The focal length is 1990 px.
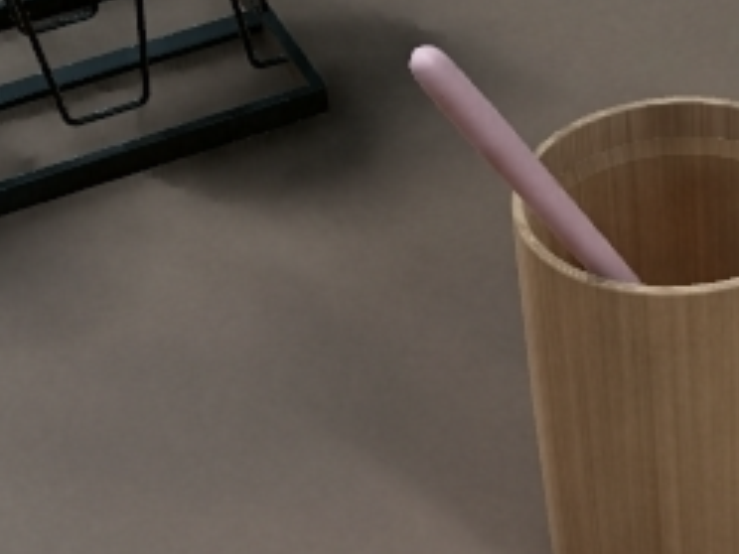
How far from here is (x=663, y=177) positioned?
0.517 metres

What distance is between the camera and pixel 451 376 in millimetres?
627

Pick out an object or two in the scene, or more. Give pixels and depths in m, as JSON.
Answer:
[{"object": "bamboo cup", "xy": [654, 492], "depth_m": 0.487}, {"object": "pink rod", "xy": [579, 233], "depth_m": 0.440}]

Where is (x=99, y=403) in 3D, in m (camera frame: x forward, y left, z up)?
(0.640, 0.085, -0.040)

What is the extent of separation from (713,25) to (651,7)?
29 millimetres

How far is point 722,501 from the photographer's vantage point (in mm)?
486

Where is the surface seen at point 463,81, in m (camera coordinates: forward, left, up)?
(0.392, -0.018, 0.038)

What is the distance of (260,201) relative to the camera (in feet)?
2.346

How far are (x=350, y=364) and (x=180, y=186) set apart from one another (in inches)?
4.94

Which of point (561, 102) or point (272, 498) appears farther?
point (561, 102)

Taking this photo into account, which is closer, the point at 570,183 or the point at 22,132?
the point at 570,183

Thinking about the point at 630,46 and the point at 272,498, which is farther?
the point at 630,46

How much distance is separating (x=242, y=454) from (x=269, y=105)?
0.173m

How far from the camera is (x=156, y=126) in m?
0.762

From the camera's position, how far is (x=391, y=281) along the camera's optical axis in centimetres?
66.9

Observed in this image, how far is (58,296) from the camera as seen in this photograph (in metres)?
0.687

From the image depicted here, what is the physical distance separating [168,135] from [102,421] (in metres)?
0.139

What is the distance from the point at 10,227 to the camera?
72.2cm
